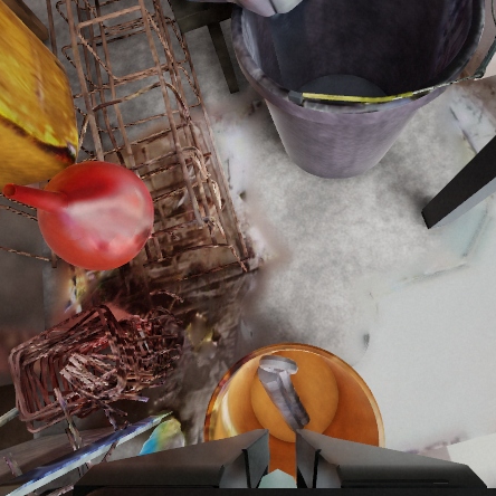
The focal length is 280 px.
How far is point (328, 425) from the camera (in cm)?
48.8
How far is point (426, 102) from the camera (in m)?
0.35
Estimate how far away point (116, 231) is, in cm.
34.6
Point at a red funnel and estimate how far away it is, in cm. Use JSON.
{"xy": [85, 194], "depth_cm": 32.7}
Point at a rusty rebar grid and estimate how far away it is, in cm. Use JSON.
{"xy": [89, 22], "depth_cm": 46.0}
